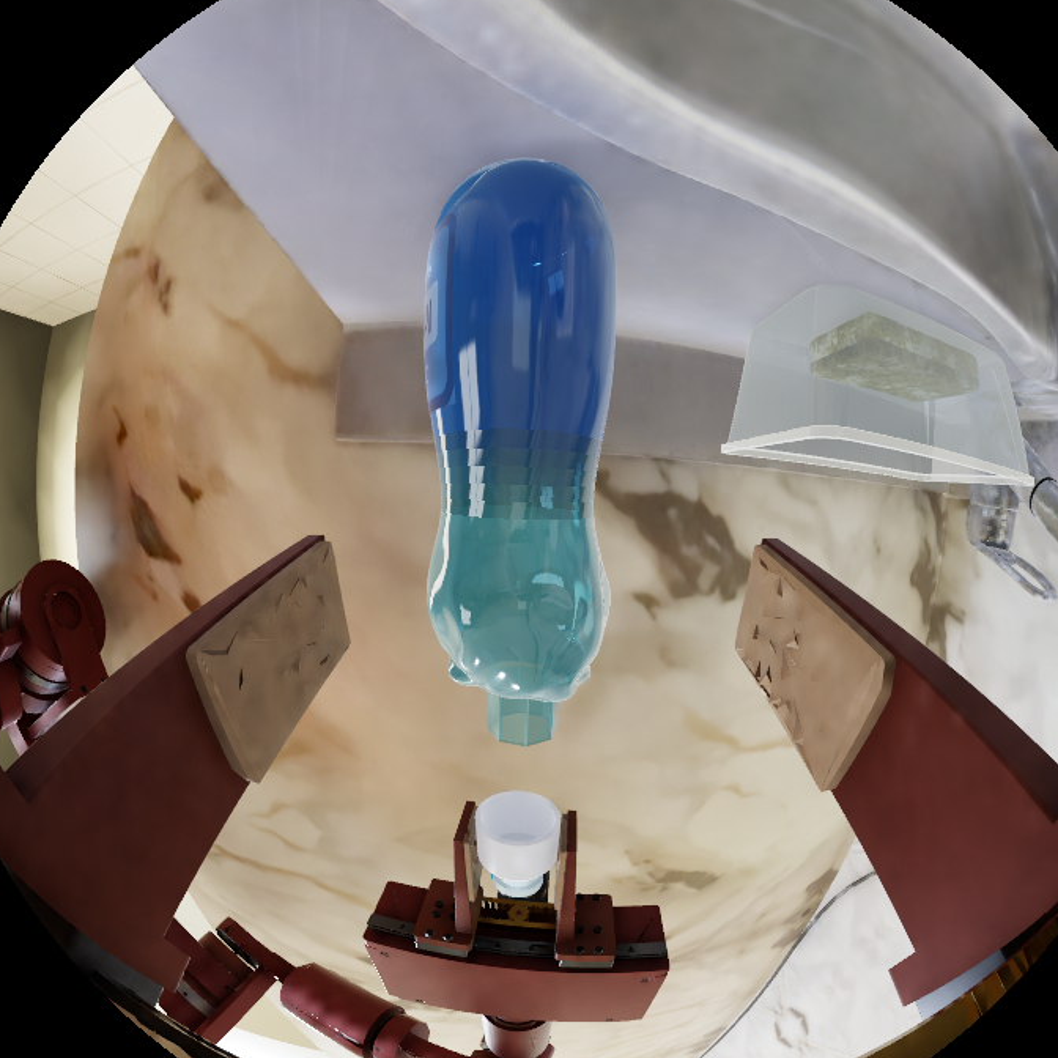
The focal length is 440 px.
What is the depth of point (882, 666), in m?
0.038
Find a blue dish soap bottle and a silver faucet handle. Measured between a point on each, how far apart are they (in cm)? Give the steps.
Blue dish soap bottle: pixel (548, 399), depth ~ 10.0 cm
Silver faucet handle: pixel (1000, 528), depth ~ 20.4 cm
Gap in the image plane ~ 33.0 cm
Depth gap = 20.4 - 10.0 = 10.4 cm
Distance = sqrt(gap in the image plane**2 + depth gap**2) = sqrt(33.0**2 + 10.4**2) = 34.6 cm
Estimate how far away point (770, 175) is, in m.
0.085
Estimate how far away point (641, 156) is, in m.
0.088
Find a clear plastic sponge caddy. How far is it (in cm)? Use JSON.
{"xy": [912, 402], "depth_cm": 13.7}
